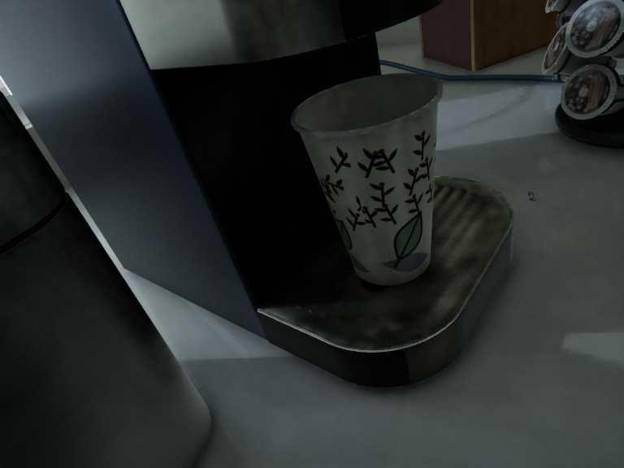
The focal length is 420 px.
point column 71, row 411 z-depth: 18.9cm
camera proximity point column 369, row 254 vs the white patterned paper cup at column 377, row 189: the white patterned paper cup at column 377, row 189
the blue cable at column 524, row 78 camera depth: 60.6cm
